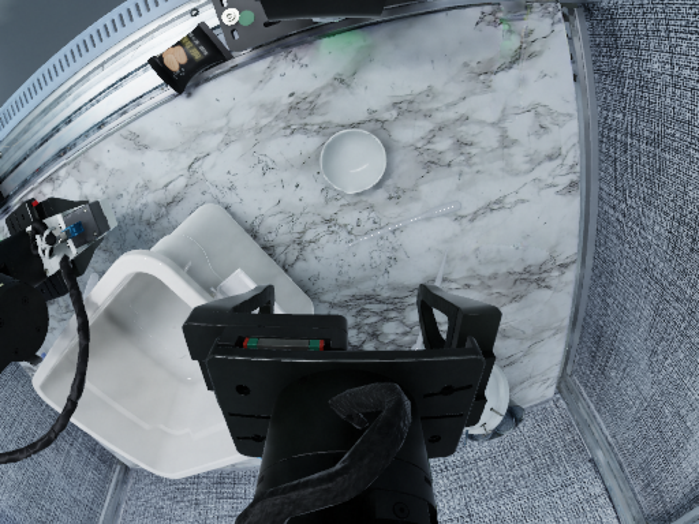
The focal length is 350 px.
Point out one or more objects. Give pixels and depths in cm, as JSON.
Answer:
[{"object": "black snack packet", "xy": [176, 56], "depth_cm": 25.3}, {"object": "thin transparent rod", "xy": [453, 208], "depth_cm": 36.4}, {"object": "round bowl", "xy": [351, 171], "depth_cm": 34.7}]

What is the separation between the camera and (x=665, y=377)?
1.058 ft

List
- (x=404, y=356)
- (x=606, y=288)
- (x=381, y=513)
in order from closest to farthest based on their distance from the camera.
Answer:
(x=381, y=513)
(x=404, y=356)
(x=606, y=288)

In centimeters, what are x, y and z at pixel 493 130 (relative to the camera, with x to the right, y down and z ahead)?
(15.6, -14.2, 33.3)

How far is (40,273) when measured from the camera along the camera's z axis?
23.4 centimetres

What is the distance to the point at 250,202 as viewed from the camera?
36.3 cm

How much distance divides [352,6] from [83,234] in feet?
0.85

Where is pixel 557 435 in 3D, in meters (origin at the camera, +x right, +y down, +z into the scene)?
(0.441, 0.369, 0.575)

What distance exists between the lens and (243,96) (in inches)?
11.95

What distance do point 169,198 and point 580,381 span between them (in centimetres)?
82.2

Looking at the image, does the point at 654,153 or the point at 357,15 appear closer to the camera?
the point at 357,15

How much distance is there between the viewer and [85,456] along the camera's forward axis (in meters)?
0.64

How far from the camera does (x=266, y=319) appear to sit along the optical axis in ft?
0.43

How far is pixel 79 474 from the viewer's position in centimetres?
59.5

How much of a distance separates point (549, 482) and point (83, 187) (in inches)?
35.79

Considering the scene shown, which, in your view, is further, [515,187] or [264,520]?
[515,187]

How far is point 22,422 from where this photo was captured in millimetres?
494

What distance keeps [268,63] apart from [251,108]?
48 millimetres
